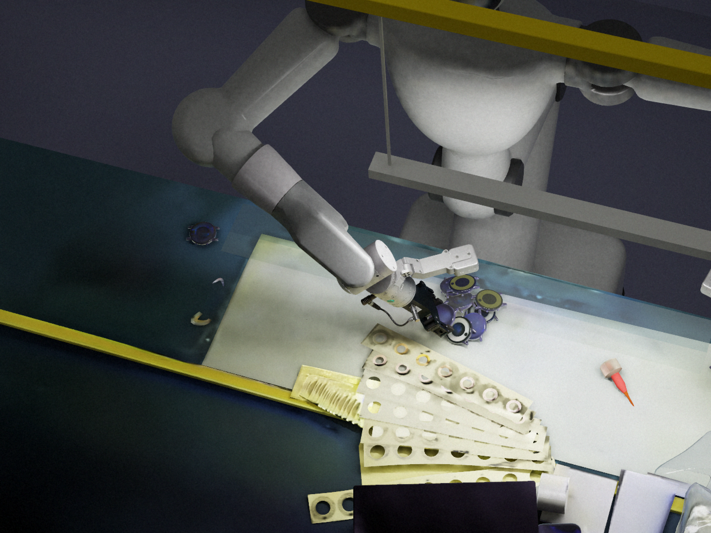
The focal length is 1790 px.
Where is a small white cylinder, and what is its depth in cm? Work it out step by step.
Position in the image: (549, 491)
Edges: (549, 511), (554, 474)
Span in pixels = sqrt((554 - 549)^2 + (511 - 474)^2) = 37 px
True span ≈ 6.0 cm
Depth = focal length * true span / span in pixels = 1790 * 6.0 / 37 = 290.3 cm
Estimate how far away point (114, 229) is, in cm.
328.9
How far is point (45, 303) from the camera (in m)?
3.205
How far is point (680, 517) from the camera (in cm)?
290.6
